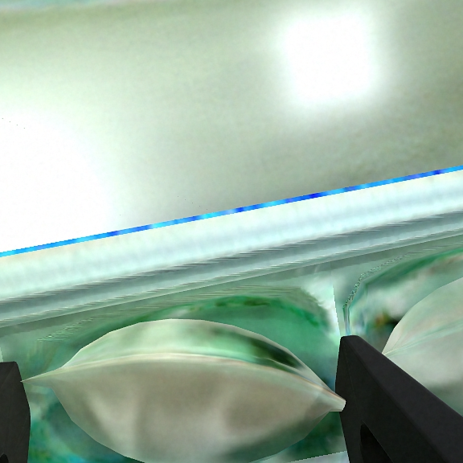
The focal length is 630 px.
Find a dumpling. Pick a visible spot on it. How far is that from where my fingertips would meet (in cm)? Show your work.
Where the fingertips would meet: at (183, 374), depth ≈ 11.0 cm
Dumpling: at (216, 419), depth ≈ 10.7 cm
Forward = object depth − fingertip depth = 10.7 − 11.0 = -0.3 cm
Right of the fingertips ≈ 0.6 cm
Down from the fingertips ≈ 0.7 cm
Total distance = √(forward² + right² + down²) = √((-0.3)² + 0.6² + 0.7²) = 1.0 cm
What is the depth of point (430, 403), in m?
0.08
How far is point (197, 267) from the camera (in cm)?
10.6
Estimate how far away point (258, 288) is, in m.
0.12
